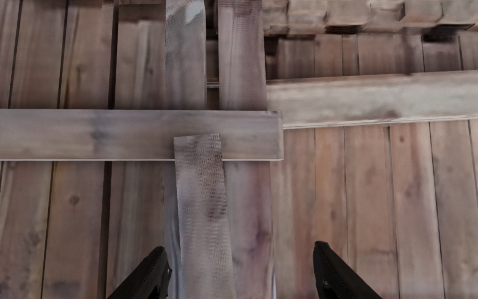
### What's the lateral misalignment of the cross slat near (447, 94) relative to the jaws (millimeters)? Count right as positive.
269

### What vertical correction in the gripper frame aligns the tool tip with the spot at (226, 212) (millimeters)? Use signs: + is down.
41

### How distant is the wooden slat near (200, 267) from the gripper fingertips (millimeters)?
89

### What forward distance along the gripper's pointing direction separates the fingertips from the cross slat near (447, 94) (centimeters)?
20.5

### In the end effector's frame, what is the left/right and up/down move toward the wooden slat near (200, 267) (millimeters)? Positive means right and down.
[-31, 73]

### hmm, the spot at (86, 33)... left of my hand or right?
left

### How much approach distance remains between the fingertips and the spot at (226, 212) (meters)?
0.067

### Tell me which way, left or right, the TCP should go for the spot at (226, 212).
left

